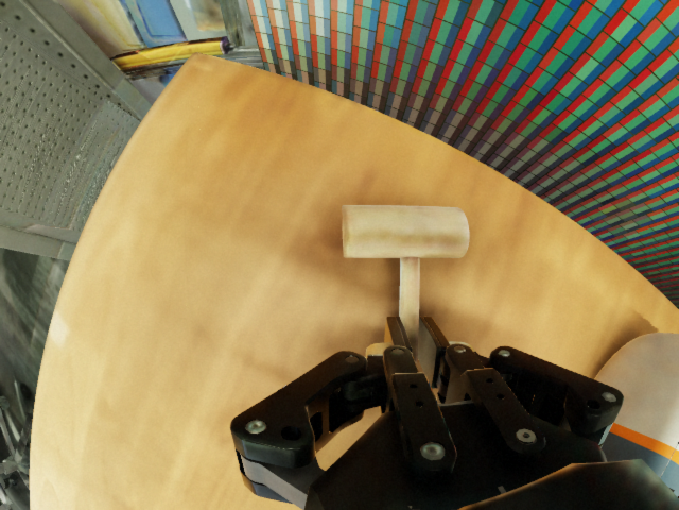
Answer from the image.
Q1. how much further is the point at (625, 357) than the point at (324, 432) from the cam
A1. approx. 0.048 m

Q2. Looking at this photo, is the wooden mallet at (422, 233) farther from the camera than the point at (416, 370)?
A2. yes

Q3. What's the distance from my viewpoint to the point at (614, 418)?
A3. approx. 0.067 m

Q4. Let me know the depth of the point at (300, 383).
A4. approx. 0.096 m

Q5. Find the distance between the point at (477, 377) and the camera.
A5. approx. 0.090 m

